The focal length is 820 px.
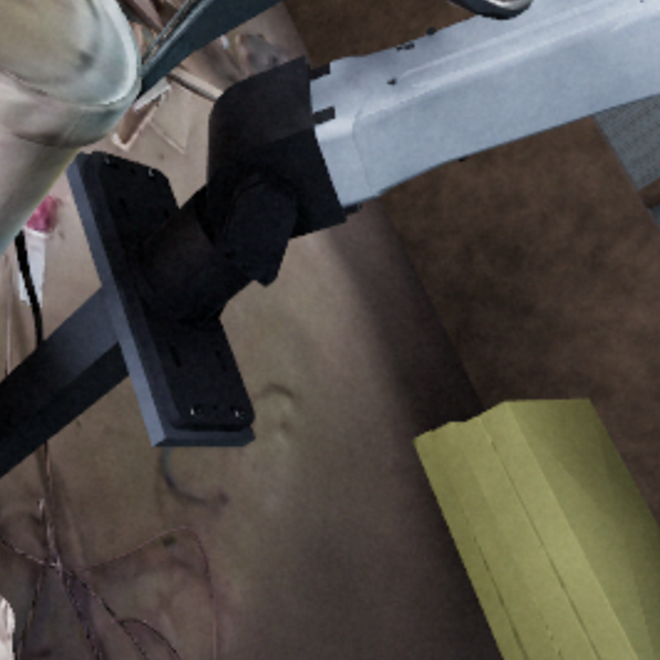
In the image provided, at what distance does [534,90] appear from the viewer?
42.5 centimetres

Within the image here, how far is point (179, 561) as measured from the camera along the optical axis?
1775 mm

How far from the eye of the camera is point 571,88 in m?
0.426

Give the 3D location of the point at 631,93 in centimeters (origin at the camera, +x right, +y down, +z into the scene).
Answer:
(13.2, -10.6, 43.2)

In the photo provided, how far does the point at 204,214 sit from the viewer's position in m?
0.480

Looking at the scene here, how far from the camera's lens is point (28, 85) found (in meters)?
0.262

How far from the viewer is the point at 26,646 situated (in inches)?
53.04

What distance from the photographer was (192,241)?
474 mm

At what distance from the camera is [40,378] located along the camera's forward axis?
0.561m

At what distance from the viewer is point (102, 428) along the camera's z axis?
5.939 feet
